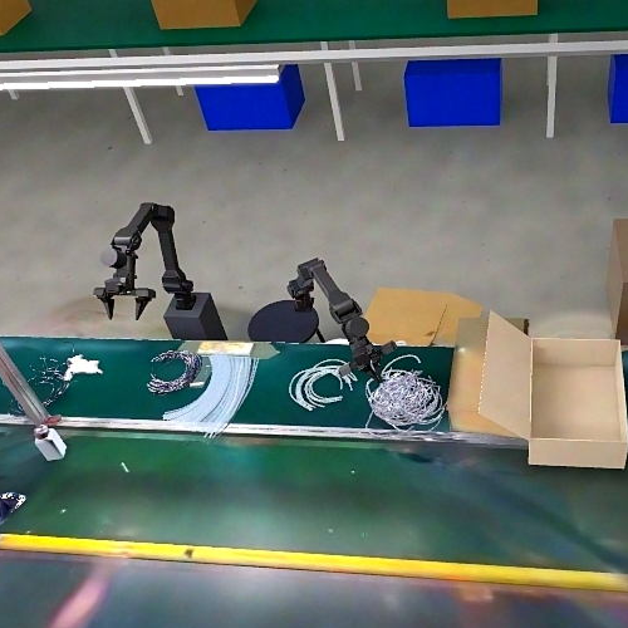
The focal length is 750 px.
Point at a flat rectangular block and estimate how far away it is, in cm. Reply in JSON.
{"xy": [256, 353], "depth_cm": 261.8}
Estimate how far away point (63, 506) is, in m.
2.255
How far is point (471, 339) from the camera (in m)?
2.386
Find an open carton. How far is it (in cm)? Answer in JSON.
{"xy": [573, 415], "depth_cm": 229.7}
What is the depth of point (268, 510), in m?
2.183
